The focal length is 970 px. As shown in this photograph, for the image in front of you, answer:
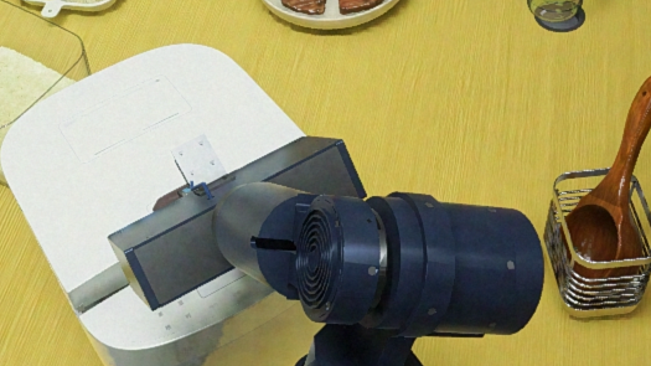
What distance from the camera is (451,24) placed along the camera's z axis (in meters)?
1.213

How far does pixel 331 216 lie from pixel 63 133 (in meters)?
0.467

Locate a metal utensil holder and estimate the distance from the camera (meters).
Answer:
(628, 295), 0.919 meters

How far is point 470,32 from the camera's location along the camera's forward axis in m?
1.202

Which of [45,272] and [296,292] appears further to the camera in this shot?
[45,272]

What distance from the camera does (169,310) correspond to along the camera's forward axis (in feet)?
2.485

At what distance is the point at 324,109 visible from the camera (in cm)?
113.7

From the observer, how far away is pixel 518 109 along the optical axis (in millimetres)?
1121

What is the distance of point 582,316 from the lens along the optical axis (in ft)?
3.106

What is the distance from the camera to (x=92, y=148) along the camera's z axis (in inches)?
33.18

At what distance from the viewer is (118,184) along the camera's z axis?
0.808 metres

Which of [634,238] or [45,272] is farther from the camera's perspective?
[45,272]

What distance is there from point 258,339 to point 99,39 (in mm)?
585

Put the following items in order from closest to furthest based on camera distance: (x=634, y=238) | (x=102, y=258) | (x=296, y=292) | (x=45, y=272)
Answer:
1. (x=296, y=292)
2. (x=102, y=258)
3. (x=634, y=238)
4. (x=45, y=272)

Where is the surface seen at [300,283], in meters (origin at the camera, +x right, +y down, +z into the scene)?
(-0.013, 0.050, 0.491)

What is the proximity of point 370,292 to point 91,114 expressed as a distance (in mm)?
493

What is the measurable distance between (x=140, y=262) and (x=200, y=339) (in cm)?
18.2

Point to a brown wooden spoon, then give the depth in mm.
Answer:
(602, 212), 949 mm

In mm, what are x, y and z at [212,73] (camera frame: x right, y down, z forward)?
(-106, -102, 901)
